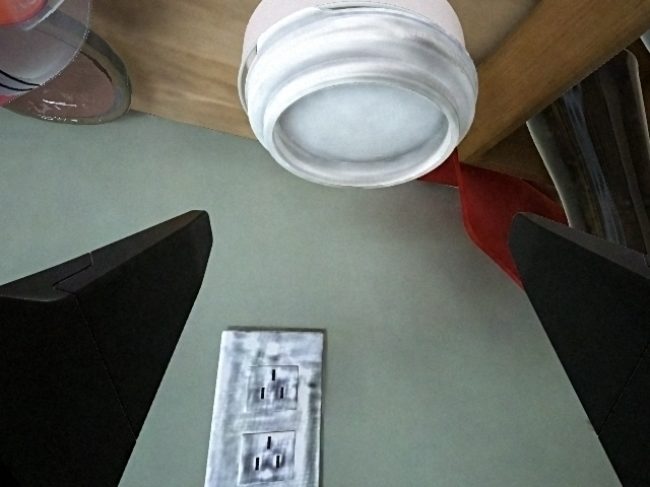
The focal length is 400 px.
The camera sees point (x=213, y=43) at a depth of 22.5cm.
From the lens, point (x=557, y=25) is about 17.8cm away.
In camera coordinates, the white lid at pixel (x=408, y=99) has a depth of 15.2cm.
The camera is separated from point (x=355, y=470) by 26.2cm.
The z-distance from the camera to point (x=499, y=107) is 20.9cm.
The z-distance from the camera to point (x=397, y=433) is 27.9cm.
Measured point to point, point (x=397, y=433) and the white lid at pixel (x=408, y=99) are 23.0cm apart.
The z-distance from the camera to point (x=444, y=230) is 35.2cm.
